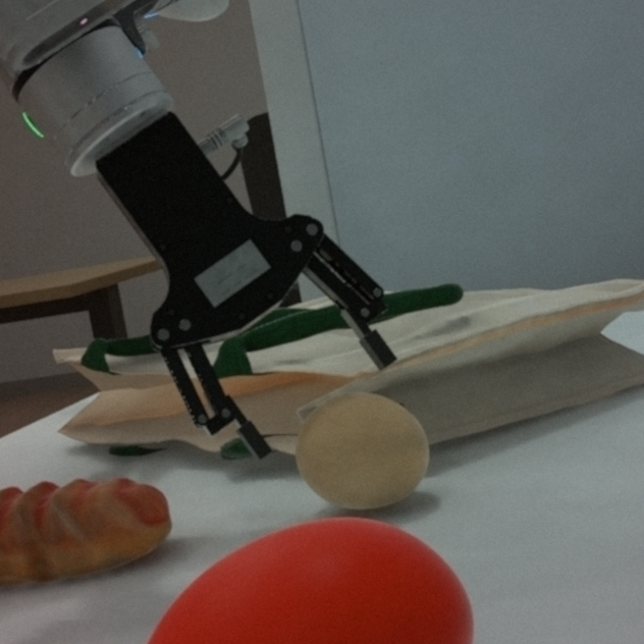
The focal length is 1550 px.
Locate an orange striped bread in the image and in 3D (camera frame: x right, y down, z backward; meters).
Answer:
[48, 529], at (-0.114, 0.086, -0.644)

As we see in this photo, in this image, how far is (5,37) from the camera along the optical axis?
592 millimetres

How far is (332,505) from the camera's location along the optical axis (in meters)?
0.704

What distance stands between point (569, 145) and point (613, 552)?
2.962 ft

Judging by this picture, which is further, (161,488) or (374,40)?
(374,40)

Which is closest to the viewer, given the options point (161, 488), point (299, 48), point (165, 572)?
point (165, 572)

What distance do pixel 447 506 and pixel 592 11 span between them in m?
0.842

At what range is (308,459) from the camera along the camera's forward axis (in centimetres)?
66.1

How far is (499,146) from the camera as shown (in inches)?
55.49

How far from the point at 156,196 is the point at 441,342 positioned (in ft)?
0.541

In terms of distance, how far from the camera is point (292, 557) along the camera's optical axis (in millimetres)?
375

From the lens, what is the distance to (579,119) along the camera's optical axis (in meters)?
1.409

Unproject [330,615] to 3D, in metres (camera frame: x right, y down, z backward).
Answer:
(0.002, 0.068, -0.358)

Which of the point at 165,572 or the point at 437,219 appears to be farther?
the point at 437,219

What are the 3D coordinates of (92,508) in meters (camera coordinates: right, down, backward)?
(-0.096, 0.078, -0.648)

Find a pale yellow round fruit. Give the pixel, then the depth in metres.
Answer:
[351, 443], 0.650 metres

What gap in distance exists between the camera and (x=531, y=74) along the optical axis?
4.606 ft

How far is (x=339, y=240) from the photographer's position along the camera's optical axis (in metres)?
1.417

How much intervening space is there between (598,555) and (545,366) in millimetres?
322
